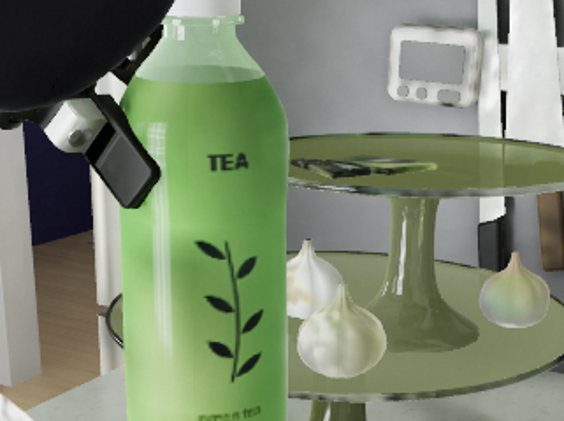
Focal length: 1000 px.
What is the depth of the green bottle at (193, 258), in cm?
38.2
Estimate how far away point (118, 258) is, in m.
1.121
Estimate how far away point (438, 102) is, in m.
0.835
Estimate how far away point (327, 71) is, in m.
0.909
